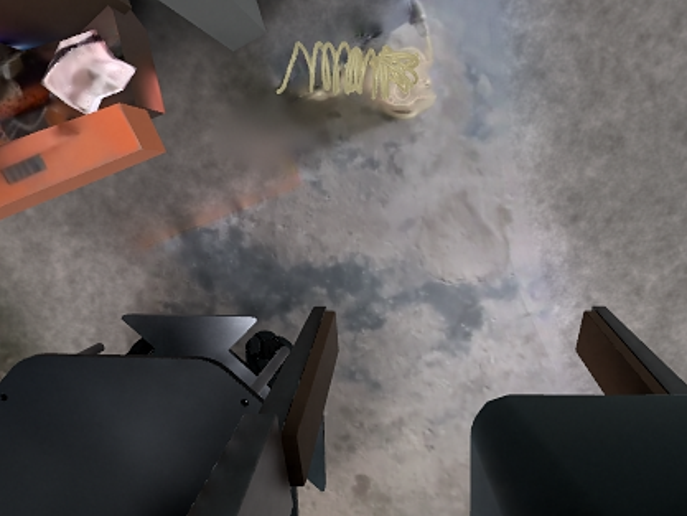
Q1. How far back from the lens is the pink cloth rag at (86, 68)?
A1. 23.5 inches.

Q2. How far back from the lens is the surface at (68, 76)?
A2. 23.9 inches.

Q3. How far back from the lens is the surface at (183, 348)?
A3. 33.1 inches.

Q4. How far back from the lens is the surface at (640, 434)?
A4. 0.7 inches.

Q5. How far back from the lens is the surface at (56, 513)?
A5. 28.5 inches.

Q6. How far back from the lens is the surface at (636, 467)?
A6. 0.6 inches.

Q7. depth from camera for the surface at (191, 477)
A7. 26.1 inches.

